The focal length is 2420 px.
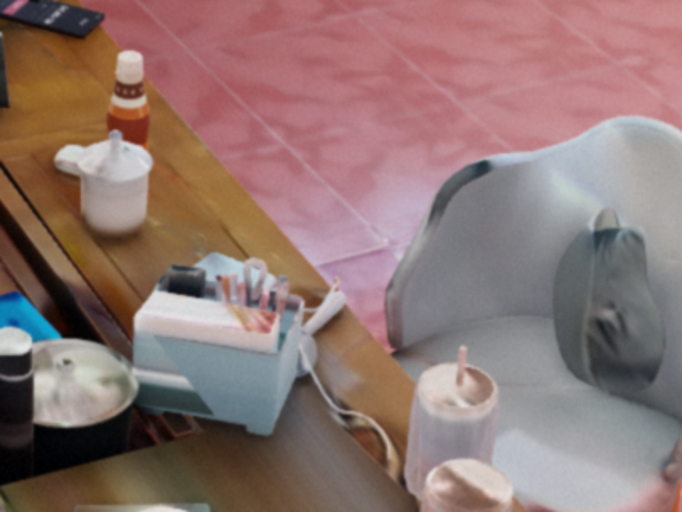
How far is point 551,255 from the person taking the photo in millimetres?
3538

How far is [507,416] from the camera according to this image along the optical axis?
336.6 centimetres

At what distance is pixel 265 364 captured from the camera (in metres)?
2.732

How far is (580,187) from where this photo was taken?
3.500 metres

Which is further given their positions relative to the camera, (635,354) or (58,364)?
(635,354)

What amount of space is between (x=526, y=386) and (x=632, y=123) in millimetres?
399

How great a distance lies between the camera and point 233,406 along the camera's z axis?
277.6cm

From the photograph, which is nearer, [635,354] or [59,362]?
[59,362]

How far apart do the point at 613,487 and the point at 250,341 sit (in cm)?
73.8

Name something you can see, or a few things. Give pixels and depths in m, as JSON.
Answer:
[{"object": "light blue pen box", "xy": [239, 383], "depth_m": 2.754}, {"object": "white mug lid", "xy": [123, 164], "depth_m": 3.064}, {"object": "black phone", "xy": [37, 17], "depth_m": 3.576}]

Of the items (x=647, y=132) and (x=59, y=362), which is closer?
(x=59, y=362)

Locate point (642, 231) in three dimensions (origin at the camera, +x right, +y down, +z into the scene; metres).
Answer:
(0.429, -0.034, 3.475)

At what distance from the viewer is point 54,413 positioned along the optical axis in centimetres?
270.2

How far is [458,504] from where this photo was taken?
2.502 meters

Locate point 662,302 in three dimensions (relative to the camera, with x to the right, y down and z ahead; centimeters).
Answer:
(45.9, 6.6, 347.8)

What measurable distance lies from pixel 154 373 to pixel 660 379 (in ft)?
3.259

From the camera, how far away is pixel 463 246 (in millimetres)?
3555

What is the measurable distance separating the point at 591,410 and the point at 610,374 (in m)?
0.068
